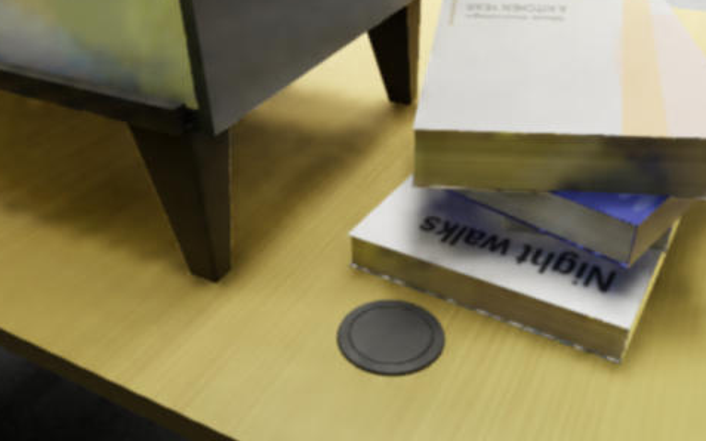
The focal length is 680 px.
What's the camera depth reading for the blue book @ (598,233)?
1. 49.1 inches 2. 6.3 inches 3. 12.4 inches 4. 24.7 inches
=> 3. 12.4 inches
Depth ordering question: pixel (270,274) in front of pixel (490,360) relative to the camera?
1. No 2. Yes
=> 1. No
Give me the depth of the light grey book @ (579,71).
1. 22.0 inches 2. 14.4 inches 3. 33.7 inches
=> 2. 14.4 inches
